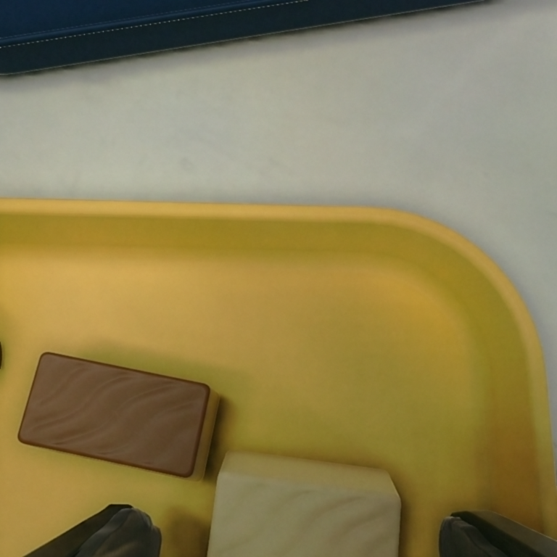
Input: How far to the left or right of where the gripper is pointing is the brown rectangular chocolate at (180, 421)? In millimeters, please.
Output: Left by 22 mm.
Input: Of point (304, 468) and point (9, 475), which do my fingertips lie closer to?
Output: Point (304, 468).
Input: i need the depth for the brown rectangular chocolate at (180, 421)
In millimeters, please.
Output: 102 mm.
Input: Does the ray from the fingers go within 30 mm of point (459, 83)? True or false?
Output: False.
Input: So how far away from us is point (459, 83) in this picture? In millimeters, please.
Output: 141 mm.
